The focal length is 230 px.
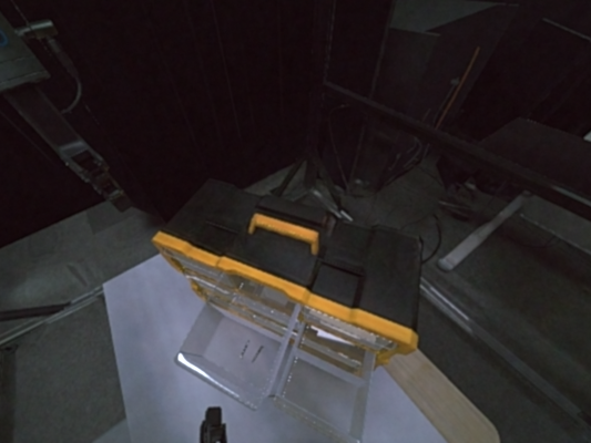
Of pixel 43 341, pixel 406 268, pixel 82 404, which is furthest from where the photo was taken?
pixel 43 341

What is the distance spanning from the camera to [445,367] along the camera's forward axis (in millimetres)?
1178

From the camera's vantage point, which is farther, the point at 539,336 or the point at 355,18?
the point at 539,336

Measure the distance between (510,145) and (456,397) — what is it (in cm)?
103.0

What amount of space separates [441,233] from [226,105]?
169.4cm

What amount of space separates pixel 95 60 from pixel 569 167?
195.9 centimetres

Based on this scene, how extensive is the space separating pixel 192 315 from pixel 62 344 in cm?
126.8

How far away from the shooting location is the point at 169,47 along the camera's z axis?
3.621 feet

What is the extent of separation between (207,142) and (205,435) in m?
1.582

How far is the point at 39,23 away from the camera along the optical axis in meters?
0.194

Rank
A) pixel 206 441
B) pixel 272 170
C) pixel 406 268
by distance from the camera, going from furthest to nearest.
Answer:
pixel 272 170
pixel 406 268
pixel 206 441

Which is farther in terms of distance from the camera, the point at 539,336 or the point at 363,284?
the point at 539,336

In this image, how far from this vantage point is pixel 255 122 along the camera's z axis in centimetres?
169.2

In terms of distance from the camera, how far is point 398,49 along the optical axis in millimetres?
1252

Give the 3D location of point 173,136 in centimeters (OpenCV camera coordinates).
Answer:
(-77.1, -53.1, 136.6)

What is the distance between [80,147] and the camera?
0.742ft

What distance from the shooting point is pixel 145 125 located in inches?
46.81

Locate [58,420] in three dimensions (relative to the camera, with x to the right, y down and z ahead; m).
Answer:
(-1.109, 0.925, 0.972)

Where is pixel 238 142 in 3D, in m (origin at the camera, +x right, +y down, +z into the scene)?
(-0.429, -0.586, 1.655)

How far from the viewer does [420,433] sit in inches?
17.50

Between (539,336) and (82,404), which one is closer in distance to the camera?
(82,404)

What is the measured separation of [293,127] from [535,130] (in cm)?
140.2

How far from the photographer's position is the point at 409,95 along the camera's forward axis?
133.1cm
